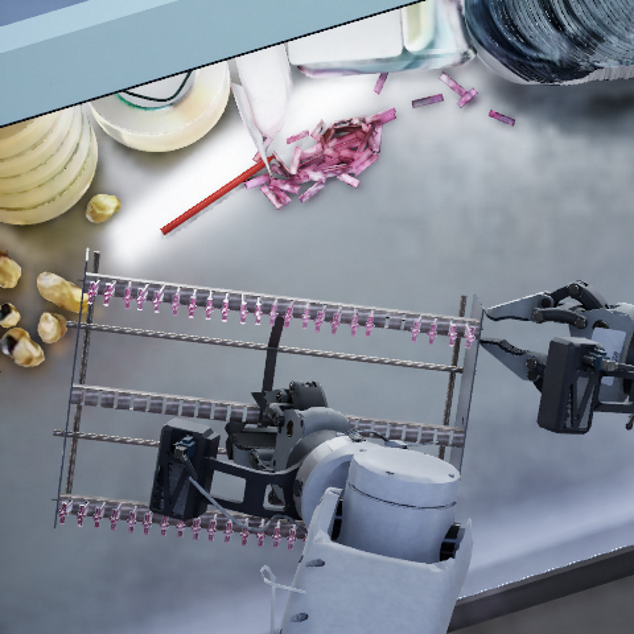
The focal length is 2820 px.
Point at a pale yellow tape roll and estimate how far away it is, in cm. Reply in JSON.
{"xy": [198, 110], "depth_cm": 242.6}
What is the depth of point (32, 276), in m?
2.44
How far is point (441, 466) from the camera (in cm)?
192.7
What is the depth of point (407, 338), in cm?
241.4
